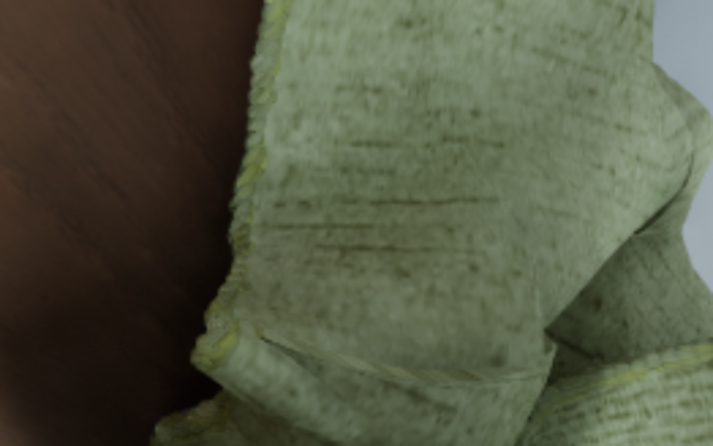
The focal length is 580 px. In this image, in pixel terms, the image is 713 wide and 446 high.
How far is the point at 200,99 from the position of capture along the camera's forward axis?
0.113m

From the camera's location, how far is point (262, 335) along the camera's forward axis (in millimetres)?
80

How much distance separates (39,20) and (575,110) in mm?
95

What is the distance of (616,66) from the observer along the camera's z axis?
0.427 ft

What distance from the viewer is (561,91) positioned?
0.407ft

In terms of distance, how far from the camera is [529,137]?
0.387 ft

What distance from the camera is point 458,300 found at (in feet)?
0.306

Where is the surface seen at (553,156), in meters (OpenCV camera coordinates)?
(0.037, -0.010, 0.118)

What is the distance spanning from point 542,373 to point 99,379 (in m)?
0.088

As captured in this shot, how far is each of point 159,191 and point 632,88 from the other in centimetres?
9.8

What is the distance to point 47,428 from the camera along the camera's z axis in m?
0.110

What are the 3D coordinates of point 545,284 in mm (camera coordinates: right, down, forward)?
(34, 13, 107)

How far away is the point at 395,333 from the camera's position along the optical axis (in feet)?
0.293

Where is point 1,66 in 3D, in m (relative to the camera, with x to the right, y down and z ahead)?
(-0.051, -0.021, 0.087)

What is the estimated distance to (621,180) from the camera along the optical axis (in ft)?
0.415
